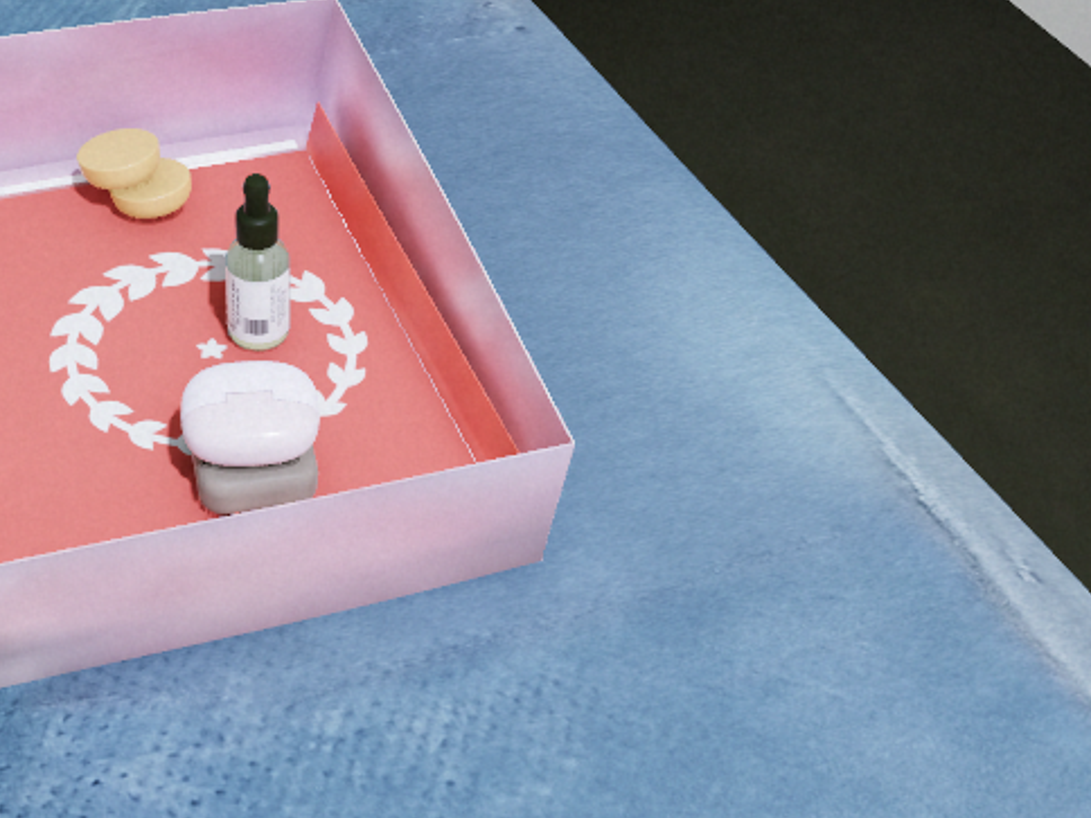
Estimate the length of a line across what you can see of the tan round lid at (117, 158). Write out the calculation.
Physical span ≈ 3.8 cm
Edge pixels: (77, 158), (159, 158)
Apparent span = 159 - 77 = 82 px
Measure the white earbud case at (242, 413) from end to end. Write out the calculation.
Physical span ≈ 5.4 cm
Edge pixels: (180, 413), (320, 413)
Apparent span = 320 - 180 = 140 px
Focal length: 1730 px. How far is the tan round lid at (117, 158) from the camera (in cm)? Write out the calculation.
Depth = focal length · physical span / apparent span = 1730 · 3.8 / 82 = 80.2 cm
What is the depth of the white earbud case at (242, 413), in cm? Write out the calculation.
Depth = focal length · physical span / apparent span = 1730 · 5.4 / 140 = 66.7 cm
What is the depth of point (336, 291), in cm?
78.9
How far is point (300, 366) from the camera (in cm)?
75.3
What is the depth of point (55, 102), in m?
0.83
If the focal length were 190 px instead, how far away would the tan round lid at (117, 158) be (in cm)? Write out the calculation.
Depth = focal length · physical span / apparent span = 190 · 3.8 / 82 = 8.8 cm
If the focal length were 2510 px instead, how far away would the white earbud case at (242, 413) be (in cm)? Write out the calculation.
Depth = focal length · physical span / apparent span = 2510 · 5.4 / 140 = 96.8 cm
